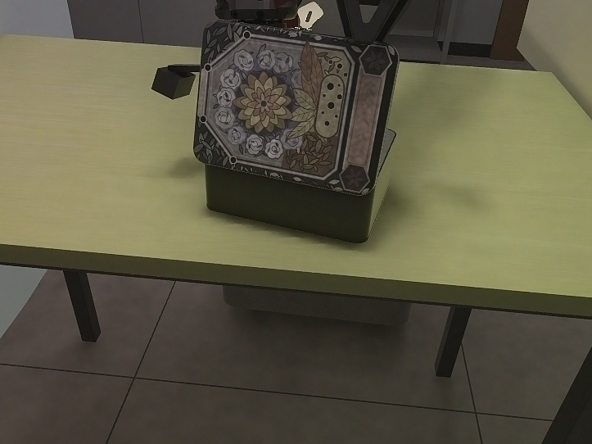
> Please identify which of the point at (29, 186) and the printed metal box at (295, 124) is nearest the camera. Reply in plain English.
Looks like the printed metal box at (295, 124).
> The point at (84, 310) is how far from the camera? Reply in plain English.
It's about 129.7 cm away.
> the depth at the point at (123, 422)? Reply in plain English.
I'd say 117.6 cm.
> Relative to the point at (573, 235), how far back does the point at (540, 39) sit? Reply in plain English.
51.1 cm farther.
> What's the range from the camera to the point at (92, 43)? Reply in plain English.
97.3 cm or so.
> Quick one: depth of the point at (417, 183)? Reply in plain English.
Depth: 60.5 cm.
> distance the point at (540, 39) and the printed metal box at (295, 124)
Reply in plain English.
I'd say 79.5 cm.
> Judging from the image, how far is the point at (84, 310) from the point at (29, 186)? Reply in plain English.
I'd say 80.2 cm.
